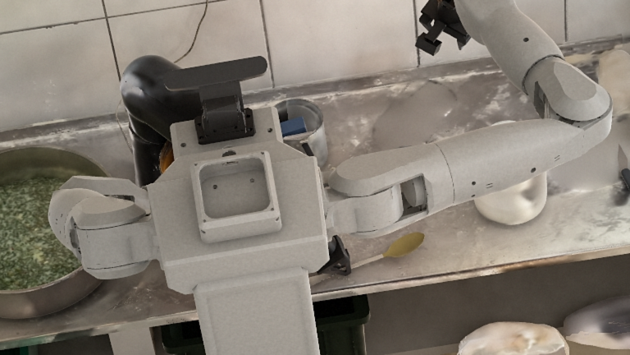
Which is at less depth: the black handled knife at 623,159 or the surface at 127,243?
The surface at 127,243
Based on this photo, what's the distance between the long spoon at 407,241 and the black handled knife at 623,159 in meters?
0.51 m
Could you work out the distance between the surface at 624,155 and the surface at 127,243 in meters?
1.37 m
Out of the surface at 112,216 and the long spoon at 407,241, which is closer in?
The surface at 112,216
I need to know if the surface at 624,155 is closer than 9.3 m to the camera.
Yes
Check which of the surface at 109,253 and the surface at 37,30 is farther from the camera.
The surface at 37,30
